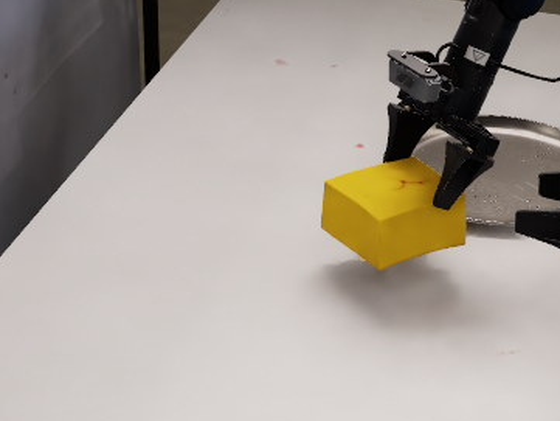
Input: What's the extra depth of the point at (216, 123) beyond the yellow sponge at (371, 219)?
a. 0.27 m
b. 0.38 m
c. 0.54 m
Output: b
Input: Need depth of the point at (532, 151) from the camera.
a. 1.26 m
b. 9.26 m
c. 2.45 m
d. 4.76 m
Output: c
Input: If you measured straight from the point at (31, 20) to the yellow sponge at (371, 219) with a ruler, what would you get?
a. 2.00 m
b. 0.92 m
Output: b
